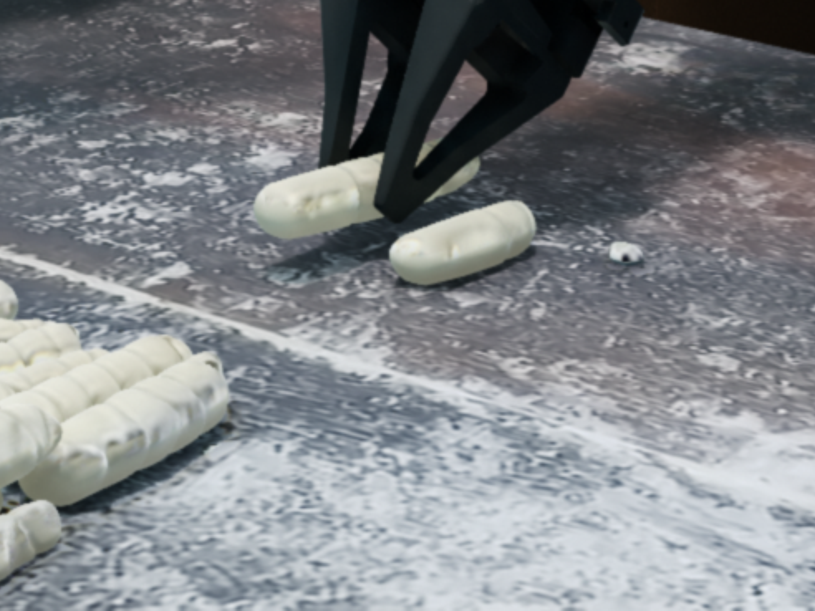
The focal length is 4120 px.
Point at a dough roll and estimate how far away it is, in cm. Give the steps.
Position in the image: (356, 189)
Opposite edges: (315, 170), (331, 229)
Apparent size = sqrt((331 - 315)**2 + (229 - 170)**2) = 61 px
Physical size ~ 2.0 cm
Distance = focal length * physical size / apparent size = 4120 * 2.0 / 61 = 135.1 cm
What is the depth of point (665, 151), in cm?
146.3
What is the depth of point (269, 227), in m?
1.324
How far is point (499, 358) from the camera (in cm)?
126.4
